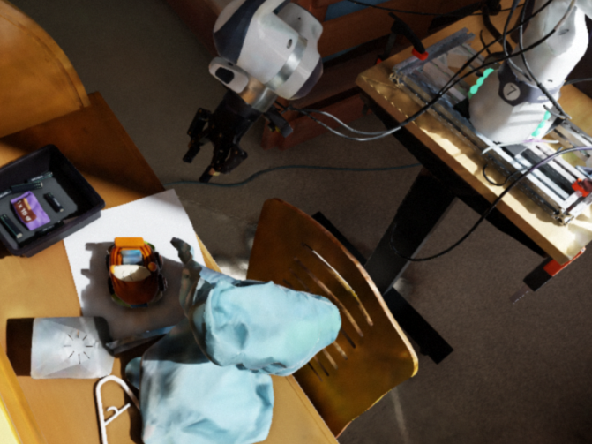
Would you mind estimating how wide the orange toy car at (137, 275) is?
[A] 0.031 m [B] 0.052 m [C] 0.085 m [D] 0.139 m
[C] 0.085 m
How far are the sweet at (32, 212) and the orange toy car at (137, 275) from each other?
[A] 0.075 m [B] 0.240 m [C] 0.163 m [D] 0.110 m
[B] 0.240 m
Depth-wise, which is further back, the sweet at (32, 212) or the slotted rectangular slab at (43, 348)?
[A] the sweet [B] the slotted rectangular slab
[A] the sweet
